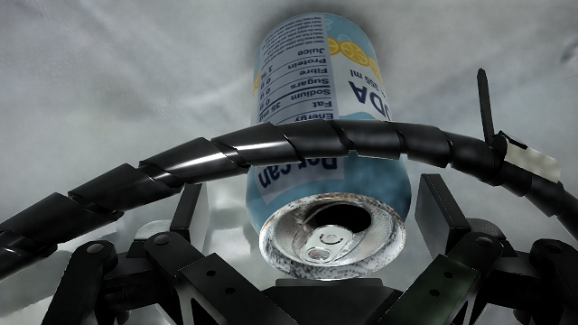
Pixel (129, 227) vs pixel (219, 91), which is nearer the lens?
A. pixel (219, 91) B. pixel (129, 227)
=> B
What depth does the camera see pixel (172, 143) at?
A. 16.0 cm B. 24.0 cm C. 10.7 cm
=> B
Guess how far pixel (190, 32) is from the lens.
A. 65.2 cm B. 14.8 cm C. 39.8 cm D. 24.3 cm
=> D
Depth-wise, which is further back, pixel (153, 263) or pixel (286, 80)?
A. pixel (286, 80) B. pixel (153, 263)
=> A
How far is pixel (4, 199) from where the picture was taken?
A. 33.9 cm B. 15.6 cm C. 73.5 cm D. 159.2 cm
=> B
